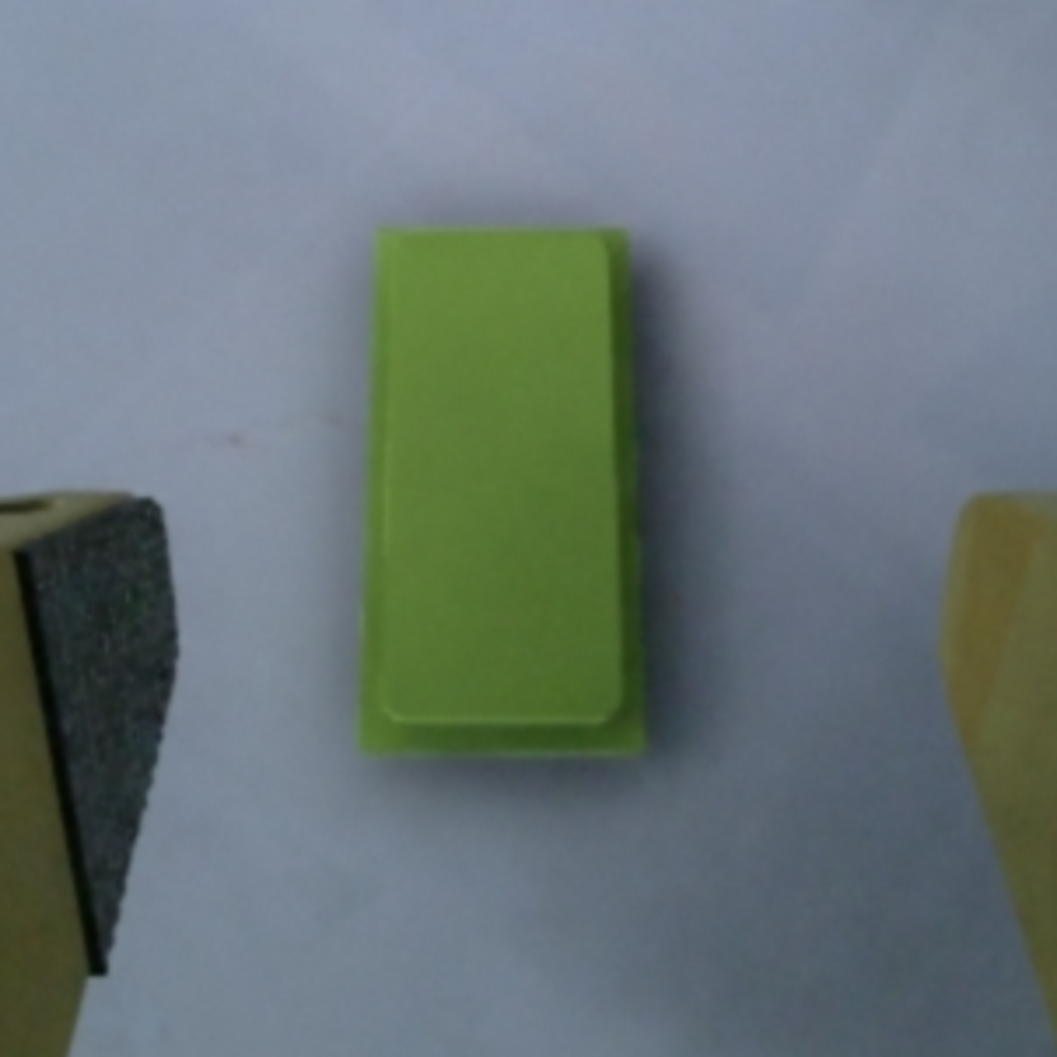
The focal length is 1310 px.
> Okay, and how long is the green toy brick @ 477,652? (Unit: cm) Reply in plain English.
Tip to tip, the green toy brick @ 477,652 measures about 6.2 centimeters.
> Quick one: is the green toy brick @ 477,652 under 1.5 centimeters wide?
no
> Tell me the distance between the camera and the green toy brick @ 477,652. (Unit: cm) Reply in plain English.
Relative to the camera, the green toy brick @ 477,652 sits at a depth of 14.3 centimeters.
